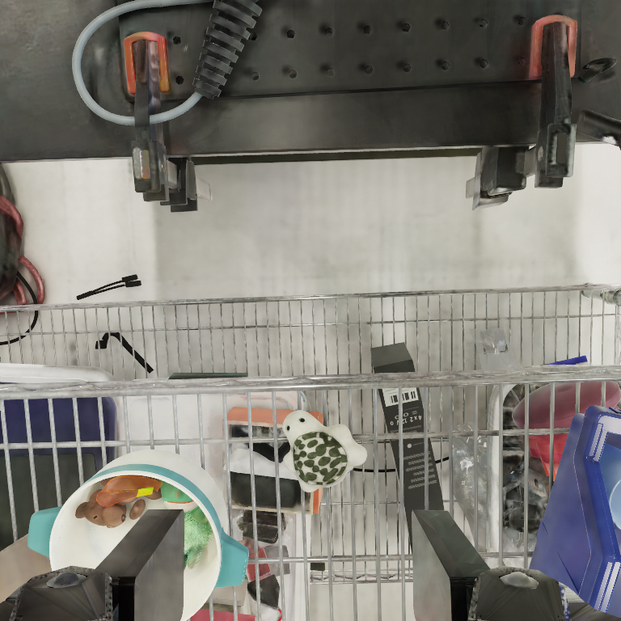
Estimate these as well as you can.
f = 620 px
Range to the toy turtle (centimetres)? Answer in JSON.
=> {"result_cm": 47.0}
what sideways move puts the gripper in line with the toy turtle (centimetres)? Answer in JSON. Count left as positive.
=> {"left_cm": -0.5}
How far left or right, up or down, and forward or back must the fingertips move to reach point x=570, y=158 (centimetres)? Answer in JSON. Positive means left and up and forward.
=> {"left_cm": -16.4, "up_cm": 15.6, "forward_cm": 24.7}
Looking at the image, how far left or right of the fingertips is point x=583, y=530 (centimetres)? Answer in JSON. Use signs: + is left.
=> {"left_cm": -18.4}
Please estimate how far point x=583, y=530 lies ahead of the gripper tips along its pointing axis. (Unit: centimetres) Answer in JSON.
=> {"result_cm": 28.3}
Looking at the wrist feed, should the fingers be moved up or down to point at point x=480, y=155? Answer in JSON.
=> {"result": "up"}
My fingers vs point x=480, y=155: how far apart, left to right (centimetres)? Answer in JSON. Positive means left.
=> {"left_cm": -13.6}
